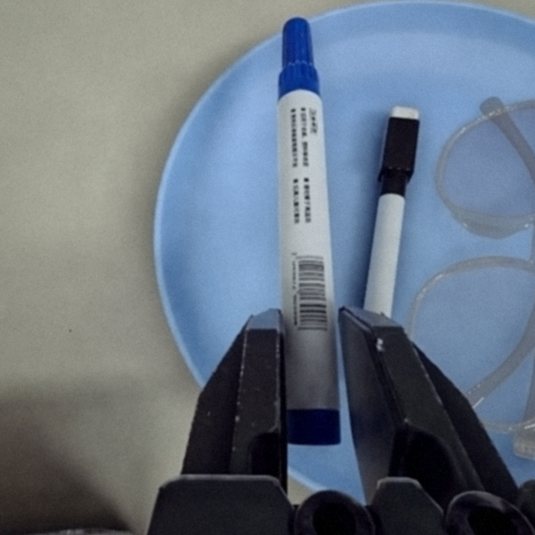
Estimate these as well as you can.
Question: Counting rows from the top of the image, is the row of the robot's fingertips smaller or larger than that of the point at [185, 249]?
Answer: larger

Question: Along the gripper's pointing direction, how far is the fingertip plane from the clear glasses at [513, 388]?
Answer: 0.9 cm

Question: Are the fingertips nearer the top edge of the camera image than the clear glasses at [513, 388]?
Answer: yes

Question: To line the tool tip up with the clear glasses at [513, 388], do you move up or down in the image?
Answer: down

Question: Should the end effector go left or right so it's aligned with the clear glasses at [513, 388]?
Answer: right

